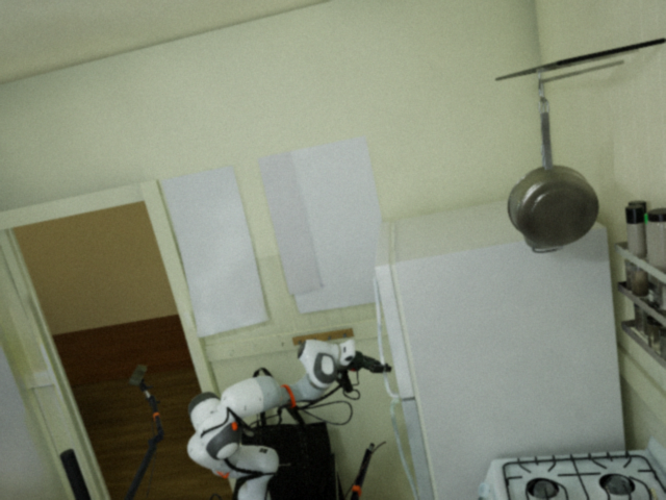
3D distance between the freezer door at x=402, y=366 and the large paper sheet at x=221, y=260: 1.18m
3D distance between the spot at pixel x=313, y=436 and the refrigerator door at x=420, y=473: 0.78m
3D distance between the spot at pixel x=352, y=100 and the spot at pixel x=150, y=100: 0.97m
